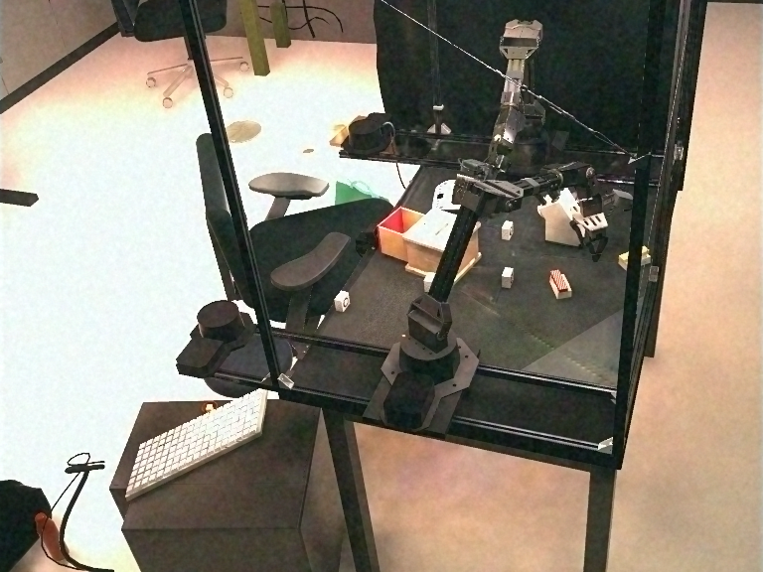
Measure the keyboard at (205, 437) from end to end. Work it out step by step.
True size ≈ 36.7 cm
Edges: (131, 474), (265, 408)
Size in the image = √((265 - 131)² + (474 - 408)²) = 149 px
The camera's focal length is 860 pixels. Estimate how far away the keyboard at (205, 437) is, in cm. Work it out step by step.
Depth = focal length × true size / size in the image = 860 × 36.7 / 149 = 211.8 cm
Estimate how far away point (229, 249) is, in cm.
238.9
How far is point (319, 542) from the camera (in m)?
2.184
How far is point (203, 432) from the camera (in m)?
2.197
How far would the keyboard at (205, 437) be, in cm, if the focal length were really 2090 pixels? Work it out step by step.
Depth = focal length × true size / size in the image = 2090 × 36.7 / 149 = 514.8 cm
